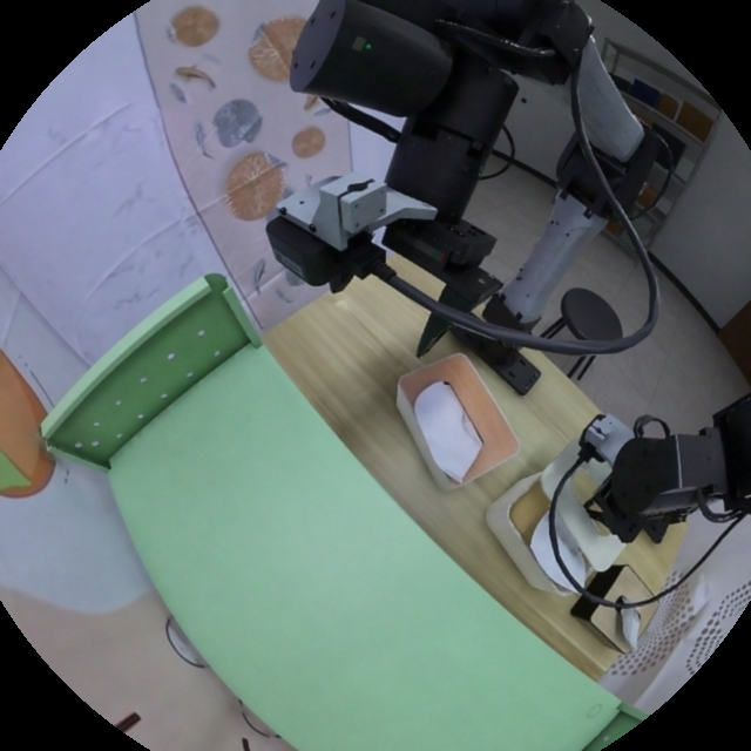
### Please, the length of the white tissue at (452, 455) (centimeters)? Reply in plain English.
The real-world length of the white tissue at (452, 455) comes to approximately 12.2 centimetres.

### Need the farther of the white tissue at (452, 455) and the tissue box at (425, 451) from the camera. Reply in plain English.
Checking the white tissue at (452, 455) against the tissue box at (425, 451), the farther from the camera turns out to be the tissue box.

